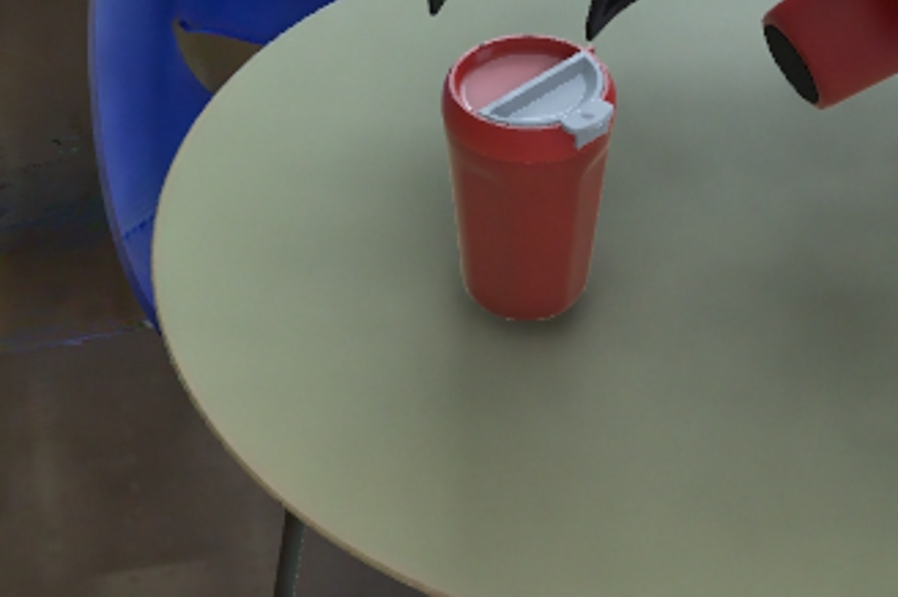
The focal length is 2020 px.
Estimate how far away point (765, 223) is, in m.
1.123
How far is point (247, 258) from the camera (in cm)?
113.8
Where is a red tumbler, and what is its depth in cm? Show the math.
Location: (510, 217)
Edges: (454, 221), (596, 223)
Span in pixels = √((596 − 454)² + (223 − 221)²) = 142 px
Real span ≈ 7.3 cm
Distance = focal length × real span / span in pixels = 2020 × 7.3 / 142 = 103.8 cm
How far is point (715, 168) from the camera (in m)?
1.163
